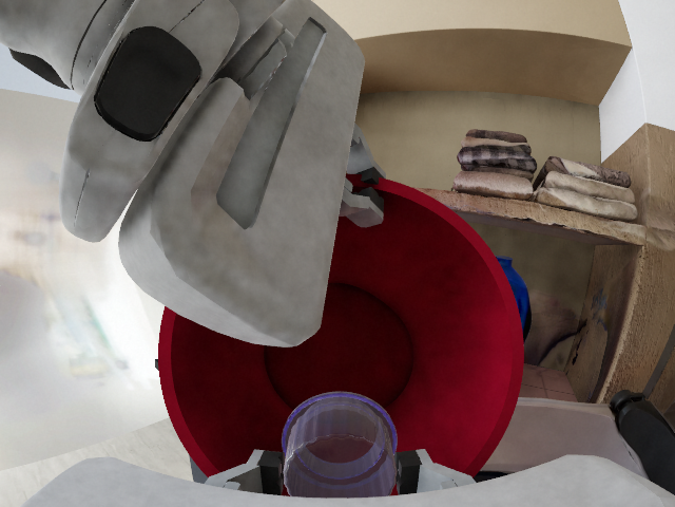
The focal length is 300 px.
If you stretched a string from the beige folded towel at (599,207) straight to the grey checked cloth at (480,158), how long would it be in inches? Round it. Around 10in.
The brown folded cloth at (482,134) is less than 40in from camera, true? yes
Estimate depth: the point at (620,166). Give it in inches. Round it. Roughly 19in.
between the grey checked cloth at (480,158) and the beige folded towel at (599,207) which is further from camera The more distant is the grey checked cloth.
